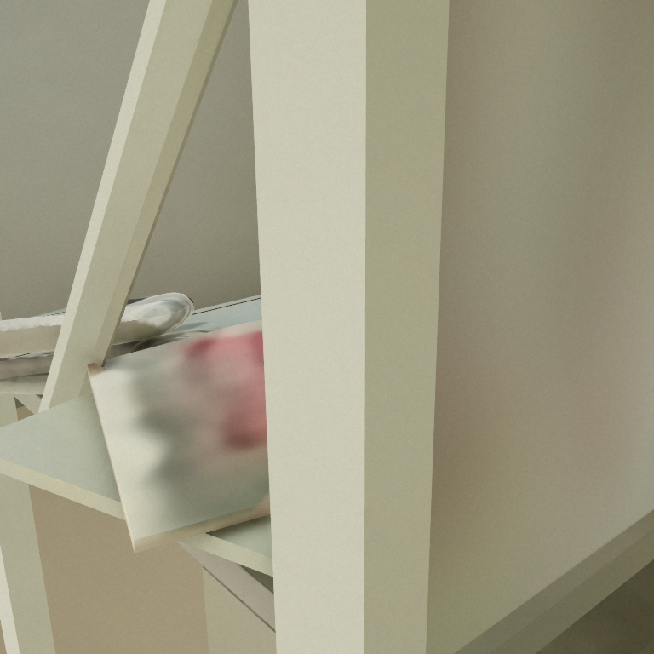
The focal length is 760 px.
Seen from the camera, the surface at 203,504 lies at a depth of 32 centimetres.
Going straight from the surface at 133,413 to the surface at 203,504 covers 10 centimetres.
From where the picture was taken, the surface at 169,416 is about 40 centimetres away.
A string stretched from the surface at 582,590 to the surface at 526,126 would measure 22 centimetres.
